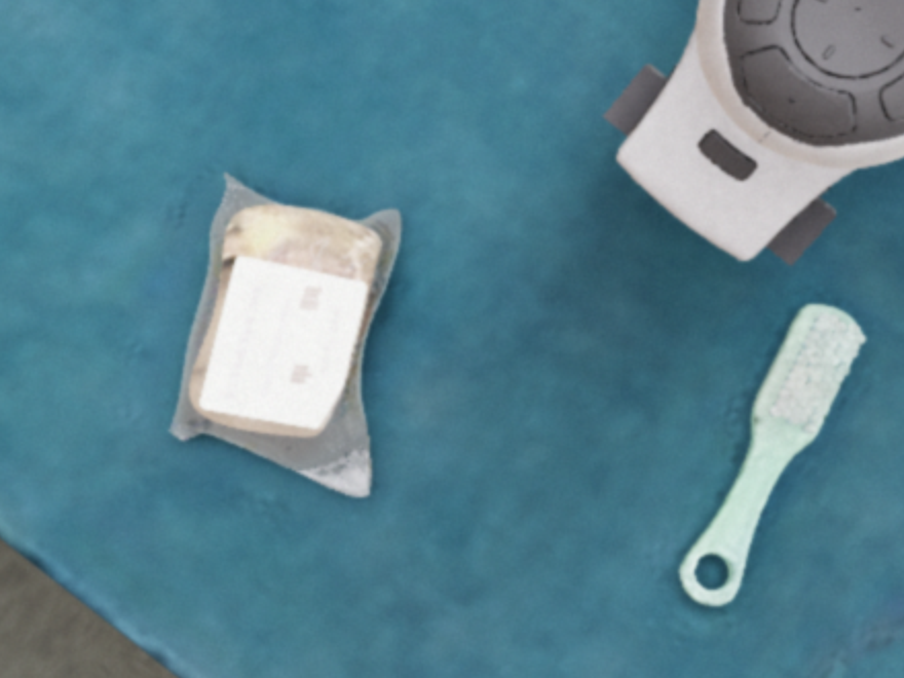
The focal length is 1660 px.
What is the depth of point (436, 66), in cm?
88.5
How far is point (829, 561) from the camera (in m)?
0.833
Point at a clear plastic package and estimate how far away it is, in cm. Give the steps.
Position in the image: (296, 393)
Edges: (269, 459), (321, 209)
Size in pixels = sqrt((321 - 269)^2 + (459 - 209)^2) = 255 px
True size: about 12.9 cm
Depth = focal length * true size / size in pixels = 1660 * 12.9 / 255 = 84.0 cm
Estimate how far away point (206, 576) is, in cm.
85.3
